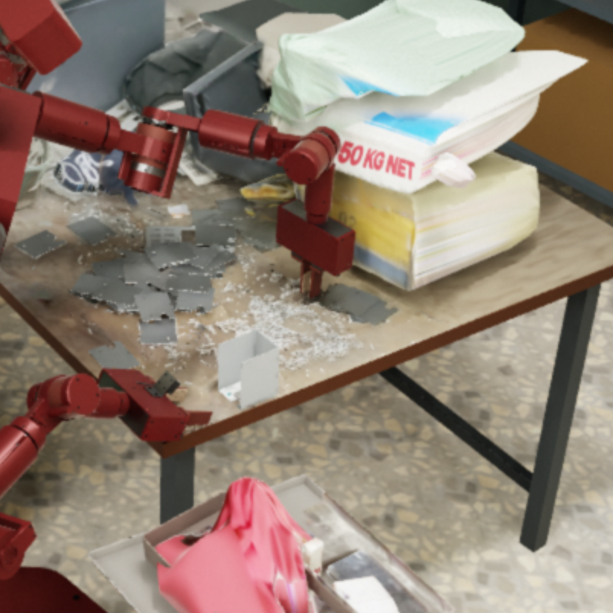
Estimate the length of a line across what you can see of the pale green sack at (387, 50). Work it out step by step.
Real size ≈ 43.1 cm
Endpoints: (271, 75), (516, 23)
Size in pixels = √((516 - 271)² + (75 - 23)²) = 250 px
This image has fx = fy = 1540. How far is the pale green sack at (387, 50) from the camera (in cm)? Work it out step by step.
Distance from the camera = focal length · real size / size in pixels = 1540 · 43.1 / 250 = 265.5 cm
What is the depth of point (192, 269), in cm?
273.9
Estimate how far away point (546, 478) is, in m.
3.133
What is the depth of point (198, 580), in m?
2.235
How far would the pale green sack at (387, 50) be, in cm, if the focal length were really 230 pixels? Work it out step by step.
Distance from the camera = focal length · real size / size in pixels = 230 · 43.1 / 250 = 39.7 cm
